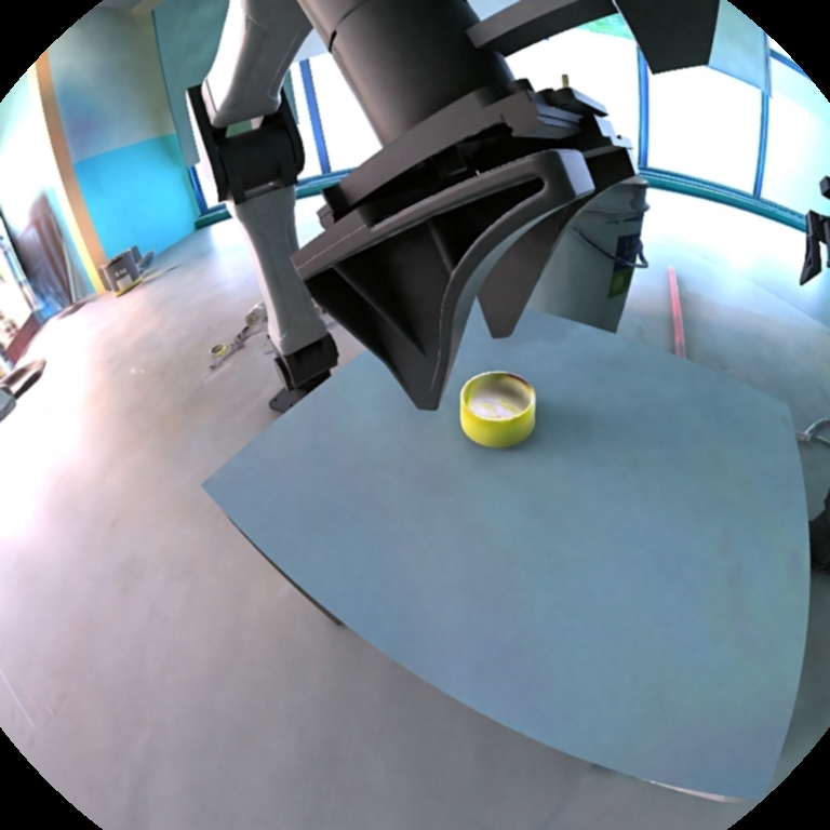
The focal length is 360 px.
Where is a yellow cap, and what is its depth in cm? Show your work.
Position in the image: (508, 407)
Endpoints: (460, 409), (534, 409)
Size in pixels = 534 - 460 = 74 px
True size ~ 3.6 cm
Depth = focal length * true size / size in pixels = 360 * 3.6 / 74 = 17.5 cm
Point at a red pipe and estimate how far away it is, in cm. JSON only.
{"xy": [677, 307], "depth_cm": 63.8}
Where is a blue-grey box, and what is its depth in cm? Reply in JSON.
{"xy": [583, 592], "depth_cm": 11.4}
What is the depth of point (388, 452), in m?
0.177
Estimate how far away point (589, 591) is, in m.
0.113
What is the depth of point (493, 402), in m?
0.188
